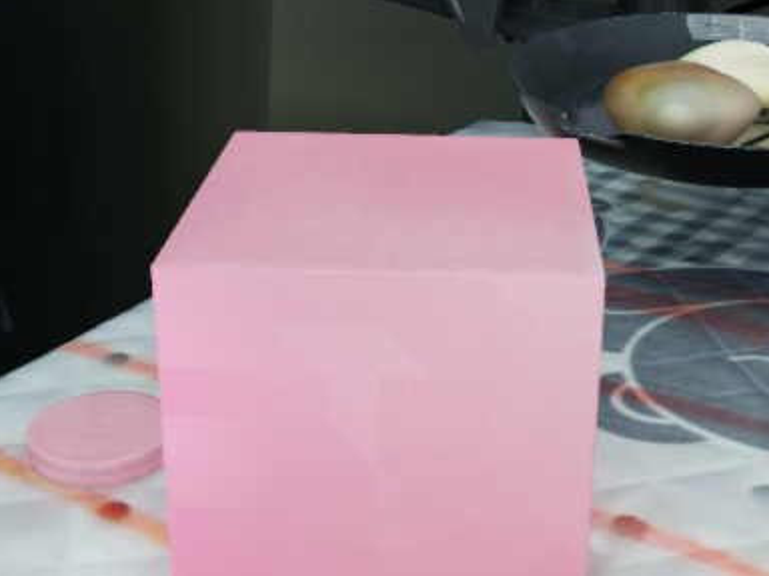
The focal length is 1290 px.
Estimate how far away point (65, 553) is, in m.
0.348
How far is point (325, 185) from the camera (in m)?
0.334
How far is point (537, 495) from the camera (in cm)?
30.2
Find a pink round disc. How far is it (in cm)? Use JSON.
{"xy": [129, 443], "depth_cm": 38.6}
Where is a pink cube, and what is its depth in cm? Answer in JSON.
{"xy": [381, 397], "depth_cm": 29.4}
